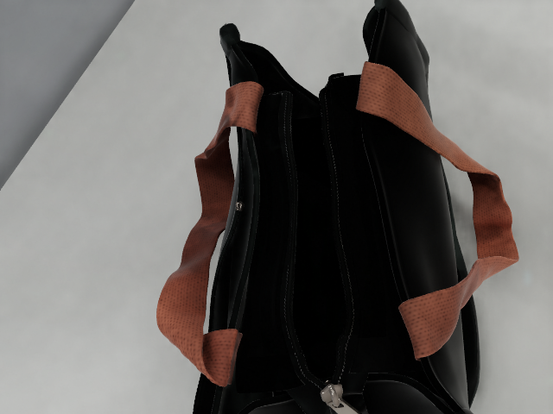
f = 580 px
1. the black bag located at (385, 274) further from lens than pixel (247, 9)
no
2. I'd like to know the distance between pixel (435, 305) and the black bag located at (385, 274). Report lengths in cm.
around 2.7 cm
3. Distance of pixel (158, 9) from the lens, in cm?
around 54.9 cm
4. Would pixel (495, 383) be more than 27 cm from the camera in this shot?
yes
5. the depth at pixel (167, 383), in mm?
around 459 mm
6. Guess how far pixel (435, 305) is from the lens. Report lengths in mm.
around 261 mm
